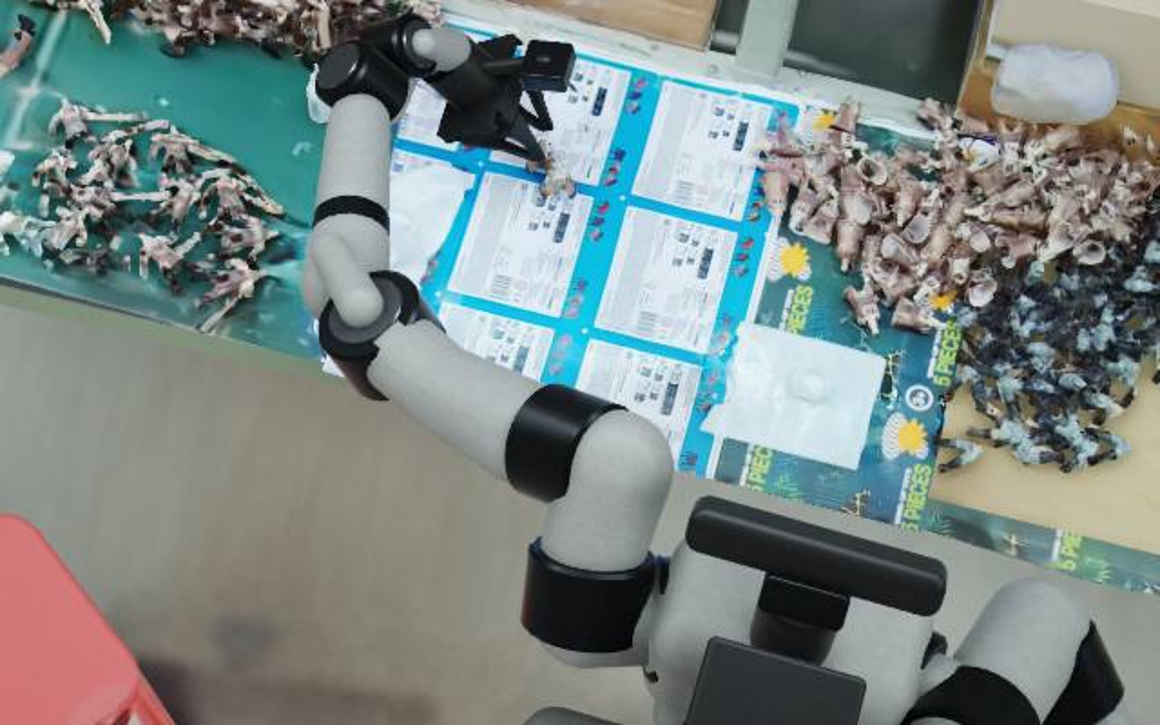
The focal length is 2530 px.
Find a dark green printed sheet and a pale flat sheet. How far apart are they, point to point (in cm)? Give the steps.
Dark green printed sheet: at (791, 280), depth ~ 236.7 cm
Pale flat sheet: at (762, 386), depth ~ 231.4 cm
Offset in the image plane ~ 10.4 cm
Depth offset = 236.7 - 231.4 = 5.3 cm
Distance = sqrt(offset in the image plane**2 + depth offset**2) = sqrt(10.4**2 + 5.3**2) = 11.7 cm
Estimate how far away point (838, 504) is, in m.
2.269
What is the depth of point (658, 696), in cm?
190.4
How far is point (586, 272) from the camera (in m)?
2.362
